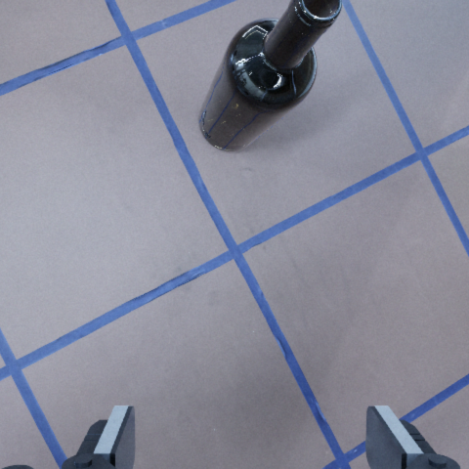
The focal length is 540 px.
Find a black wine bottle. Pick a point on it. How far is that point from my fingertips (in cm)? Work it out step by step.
Where the fingertips would meet: pixel (249, 423), depth: about 20.4 cm
Black wine bottle: pixel (281, 59), depth: about 36.4 cm
Ahead = object depth - fingertip depth = 36.4 - 20.4 = 16.0 cm
Right of the fingertips: about 3.1 cm
Down from the fingertips: about -19.1 cm
Distance = sqrt(ahead^2 + right^2 + down^2) = sqrt(16.0^2 + 3.1^2 + (-19.1)^2) = 25.1 cm
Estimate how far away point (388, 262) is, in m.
0.58
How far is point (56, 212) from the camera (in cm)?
51.5
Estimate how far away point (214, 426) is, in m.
0.53
